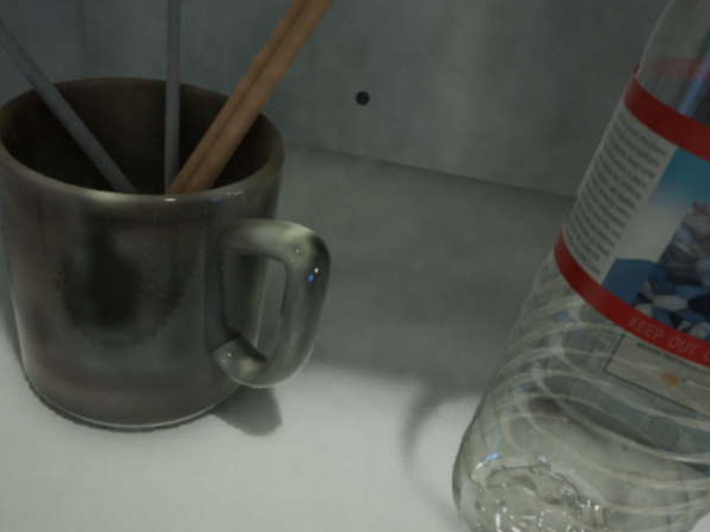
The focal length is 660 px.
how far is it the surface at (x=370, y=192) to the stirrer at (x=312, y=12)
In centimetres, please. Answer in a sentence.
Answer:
Taking depth into account, the surface at (x=370, y=192) and the stirrer at (x=312, y=12) are 16.6 cm apart.
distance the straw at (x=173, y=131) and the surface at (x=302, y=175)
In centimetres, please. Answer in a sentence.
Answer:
The estimated distance from the surface at (x=302, y=175) to the straw at (x=173, y=131) is 15.5 cm.
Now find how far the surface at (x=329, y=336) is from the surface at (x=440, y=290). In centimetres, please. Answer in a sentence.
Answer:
A string stretched from the surface at (x=440, y=290) to the surface at (x=329, y=336) would measure 6.3 cm.
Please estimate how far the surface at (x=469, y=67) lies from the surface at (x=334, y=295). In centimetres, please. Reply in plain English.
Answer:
Straight-line distance, the surface at (x=469, y=67) to the surface at (x=334, y=295): 16.1 cm.
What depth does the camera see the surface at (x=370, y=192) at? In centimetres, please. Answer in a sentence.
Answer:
The surface at (x=370, y=192) has a depth from the camera of 35.6 cm.
